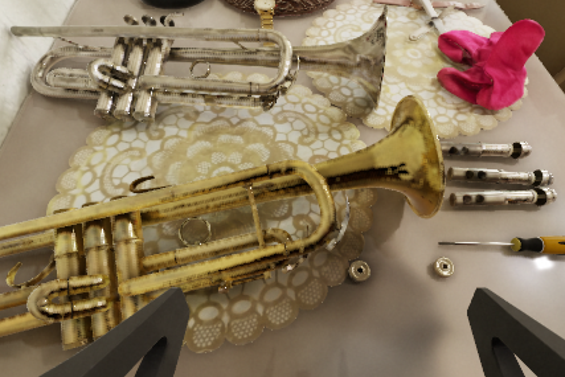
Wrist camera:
does the gripper need to shift left to line up with the silver valve piston @ (500, 176) -> No.
Is the silver trumpet @ (122, 97) left or right of the gripper, and by how much? (Unit: millimetres) Count right as positive. -> -247
How far should the end effector advance along its axis to be level with the silver valve piston @ (500, 176)? (Unit: millimetres) -> 246
Is the pointing axis of your fingers within 50 mm of pixel (405, 121)? -> No.
